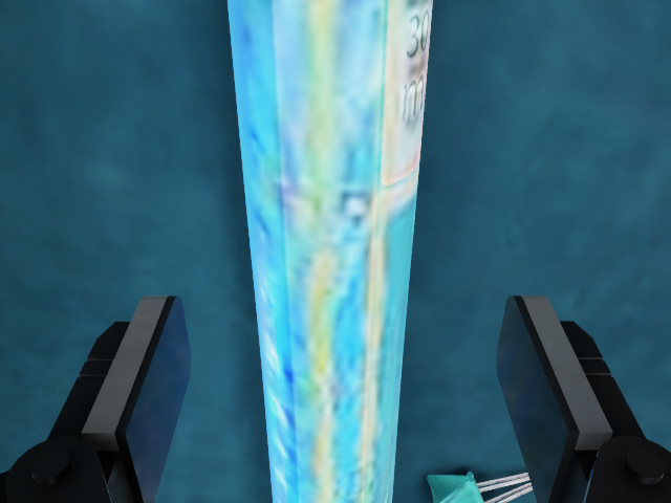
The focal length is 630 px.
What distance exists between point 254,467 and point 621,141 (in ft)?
0.63

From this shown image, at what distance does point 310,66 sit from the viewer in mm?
127

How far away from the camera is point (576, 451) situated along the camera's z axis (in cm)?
9.6

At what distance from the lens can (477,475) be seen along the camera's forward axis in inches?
10.70

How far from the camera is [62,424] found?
3.95 inches

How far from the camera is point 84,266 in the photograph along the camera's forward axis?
0.21 metres

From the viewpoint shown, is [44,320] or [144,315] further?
[44,320]

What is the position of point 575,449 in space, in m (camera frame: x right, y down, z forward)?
(0.037, 0.030, 0.096)

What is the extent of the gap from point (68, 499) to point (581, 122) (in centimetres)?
16.2

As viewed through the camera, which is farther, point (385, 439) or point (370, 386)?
point (385, 439)

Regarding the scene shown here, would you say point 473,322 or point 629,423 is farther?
point 473,322

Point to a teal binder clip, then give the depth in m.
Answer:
[452,494], 0.261 m

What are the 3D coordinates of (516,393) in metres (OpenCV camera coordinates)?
(0.035, 0.027, 0.121)

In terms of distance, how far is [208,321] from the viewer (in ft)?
0.73

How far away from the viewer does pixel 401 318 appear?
0.588 ft

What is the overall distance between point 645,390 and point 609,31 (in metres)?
0.14

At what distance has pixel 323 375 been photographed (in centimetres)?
17.6

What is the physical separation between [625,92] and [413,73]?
0.253 ft
